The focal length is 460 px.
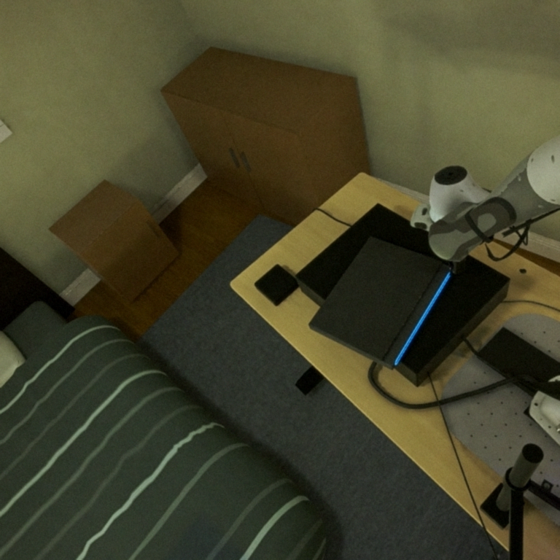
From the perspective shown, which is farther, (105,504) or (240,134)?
(240,134)

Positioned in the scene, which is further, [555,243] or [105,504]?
[555,243]

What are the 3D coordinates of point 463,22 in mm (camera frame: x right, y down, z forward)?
(683, -960, 1729)

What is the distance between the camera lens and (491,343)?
3.996 feet

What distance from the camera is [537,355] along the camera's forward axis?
1169mm

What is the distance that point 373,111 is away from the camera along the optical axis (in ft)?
7.867

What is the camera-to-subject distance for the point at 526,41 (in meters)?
1.631

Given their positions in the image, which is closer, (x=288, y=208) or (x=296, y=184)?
(x=296, y=184)

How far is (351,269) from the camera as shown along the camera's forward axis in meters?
1.361

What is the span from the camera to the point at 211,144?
9.300 ft

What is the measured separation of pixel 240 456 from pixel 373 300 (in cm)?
96.1

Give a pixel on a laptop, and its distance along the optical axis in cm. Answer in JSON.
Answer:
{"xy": [393, 289], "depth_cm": 128.5}

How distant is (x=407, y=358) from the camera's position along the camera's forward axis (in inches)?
46.95

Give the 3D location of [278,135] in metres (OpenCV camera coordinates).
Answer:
(-0.005, -0.699, 2.245)

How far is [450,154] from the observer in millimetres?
2266

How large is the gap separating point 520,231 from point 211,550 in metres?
2.003

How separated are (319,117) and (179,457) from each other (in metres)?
1.635

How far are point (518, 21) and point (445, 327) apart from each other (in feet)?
3.782
